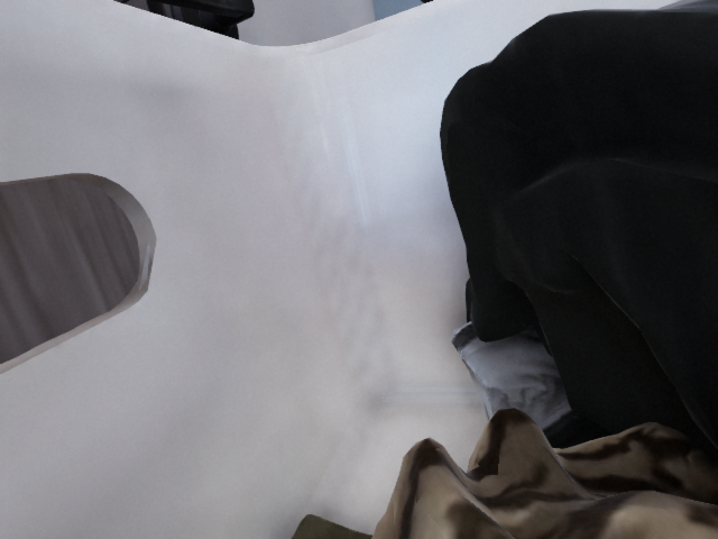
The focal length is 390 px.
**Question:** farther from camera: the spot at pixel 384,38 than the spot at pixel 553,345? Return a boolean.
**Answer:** True

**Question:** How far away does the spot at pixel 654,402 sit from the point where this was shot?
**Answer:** 0.076 m

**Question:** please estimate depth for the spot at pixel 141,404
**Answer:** 0.082 m

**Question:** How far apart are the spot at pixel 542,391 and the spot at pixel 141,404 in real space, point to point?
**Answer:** 0.103 m

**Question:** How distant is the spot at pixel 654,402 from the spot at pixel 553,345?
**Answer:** 0.026 m

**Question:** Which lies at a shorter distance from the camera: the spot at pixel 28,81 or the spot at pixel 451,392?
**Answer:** The spot at pixel 28,81

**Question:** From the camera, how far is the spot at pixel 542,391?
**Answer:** 0.113 m

